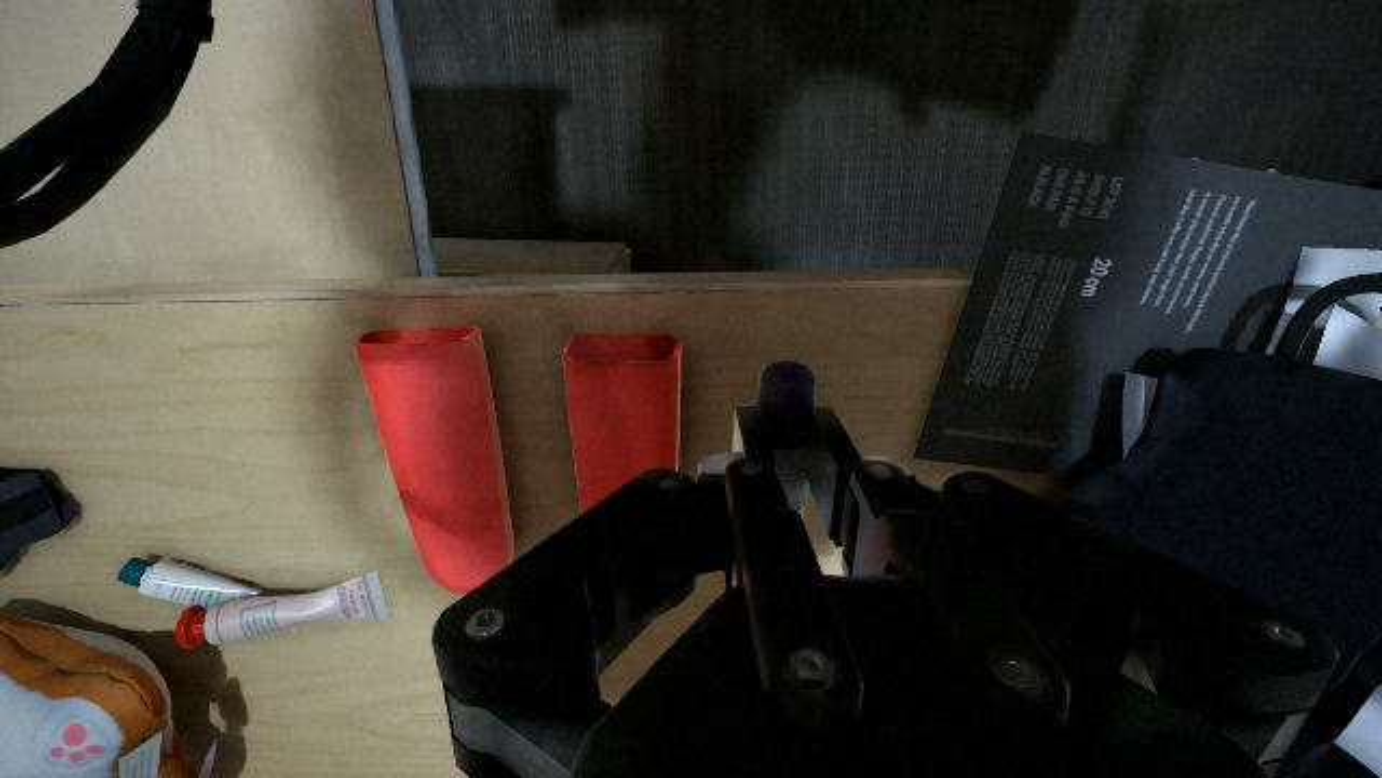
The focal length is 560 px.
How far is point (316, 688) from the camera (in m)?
0.287
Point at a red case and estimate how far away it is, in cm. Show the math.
Pixel: (400, 370)
Endpoints: (391, 469), (500, 441)
Apparent size = sqrt((500 - 391)^2 + (469 - 441)^2) = 113 px
Real size ≈ 4.2 cm
Depth = focal length * real size / apparent size = 560 * 4.2 / 113 = 20.8 cm
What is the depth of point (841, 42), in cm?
83.8
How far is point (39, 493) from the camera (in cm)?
23.7
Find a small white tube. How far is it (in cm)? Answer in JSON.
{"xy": [152, 584], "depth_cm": 24.2}
